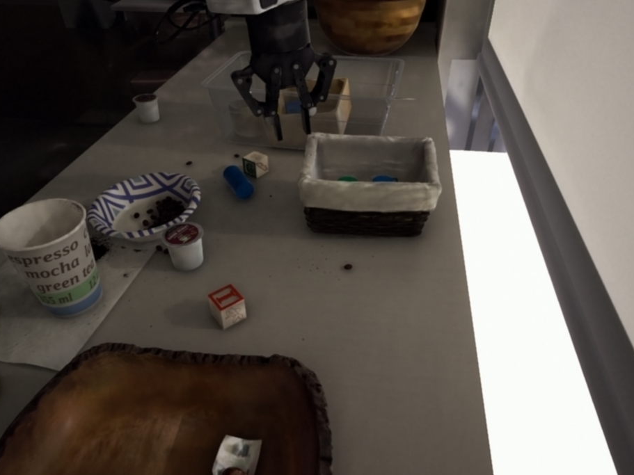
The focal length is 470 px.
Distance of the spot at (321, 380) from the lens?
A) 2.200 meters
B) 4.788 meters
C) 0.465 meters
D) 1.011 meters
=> C
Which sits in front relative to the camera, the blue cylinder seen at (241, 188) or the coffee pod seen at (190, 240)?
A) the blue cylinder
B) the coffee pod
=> B
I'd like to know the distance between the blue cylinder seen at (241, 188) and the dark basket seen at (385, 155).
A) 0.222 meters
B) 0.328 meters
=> A
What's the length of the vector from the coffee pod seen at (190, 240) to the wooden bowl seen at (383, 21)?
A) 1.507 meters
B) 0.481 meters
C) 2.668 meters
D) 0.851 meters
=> D
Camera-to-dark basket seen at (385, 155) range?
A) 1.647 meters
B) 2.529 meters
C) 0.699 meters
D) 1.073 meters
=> C
